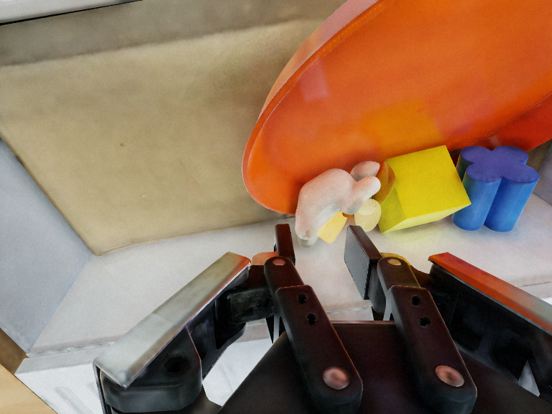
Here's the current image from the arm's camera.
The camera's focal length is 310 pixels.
whats closer to the camera pixel (128,70) or pixel (261,248)
Answer: pixel (128,70)
Determine the distance from the blue toy block near (502,190) to the pale pink toy near (347,197). Use mm.
Answer: 90 millimeters
What's the as-the-crow-flies distance from pixel (128,70) to pixel (261,248)? Use mm.
Answer: 131 millimeters
I want to know how far the pale pink toy near (347,197) is from the camera. Use mm.
Answer: 176 millimeters
Give me the depth of the blue toy block near (502,190). Use mm.
Answer: 179 millimeters
How far back from the lens is pixel (16,352)? Use mm.
Answer: 163 millimeters
Please give distance of pixel (19,267) from pixel (189,65). Use mm.
Answer: 145 millimeters
How far does pixel (489,270) sit from pixel (57,106)? Use mm.
Answer: 254 millimeters
